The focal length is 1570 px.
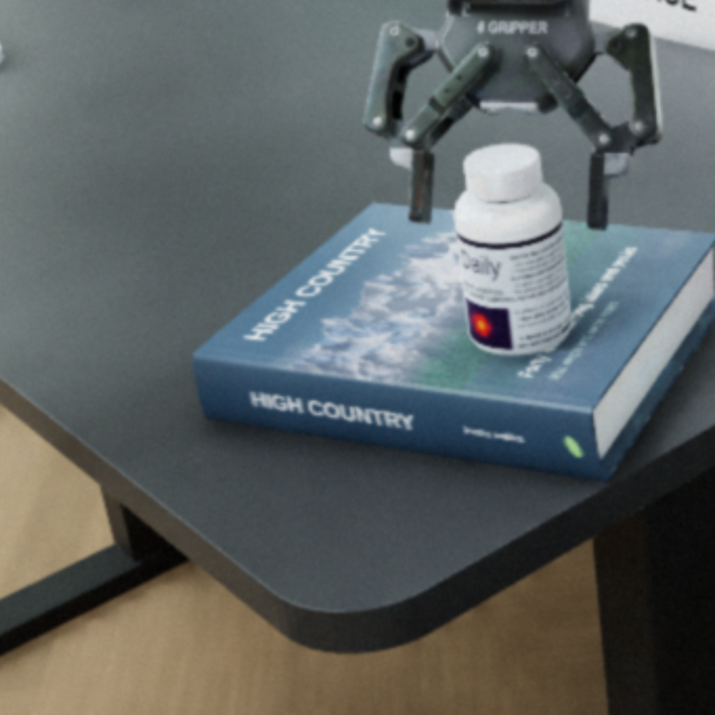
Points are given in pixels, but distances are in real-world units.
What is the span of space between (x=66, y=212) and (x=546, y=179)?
0.363 m

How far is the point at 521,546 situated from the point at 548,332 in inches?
4.70

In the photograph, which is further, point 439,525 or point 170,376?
point 170,376

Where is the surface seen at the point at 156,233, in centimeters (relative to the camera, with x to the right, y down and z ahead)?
(-14.4, -8.9, 114.9)

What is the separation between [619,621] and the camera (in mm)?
1104

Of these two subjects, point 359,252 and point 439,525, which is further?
point 359,252

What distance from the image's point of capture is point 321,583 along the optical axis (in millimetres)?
745

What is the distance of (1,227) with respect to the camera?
3.938 ft

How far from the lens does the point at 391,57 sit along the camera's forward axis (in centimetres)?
81.7

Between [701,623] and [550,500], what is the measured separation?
14.83 inches

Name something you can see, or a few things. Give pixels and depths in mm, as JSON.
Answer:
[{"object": "blue book", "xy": [388, 359], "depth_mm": 836}, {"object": "white pill bottle", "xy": [489, 233], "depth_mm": 785}]

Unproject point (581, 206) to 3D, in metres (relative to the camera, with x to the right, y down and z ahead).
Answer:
(0.156, -0.105, 1.087)

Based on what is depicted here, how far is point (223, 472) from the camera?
2.773ft

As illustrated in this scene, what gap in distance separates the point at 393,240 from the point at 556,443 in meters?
0.238

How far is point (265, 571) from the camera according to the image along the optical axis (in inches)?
29.95

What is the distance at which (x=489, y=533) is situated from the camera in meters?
0.759

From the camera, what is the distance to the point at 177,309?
1032 millimetres
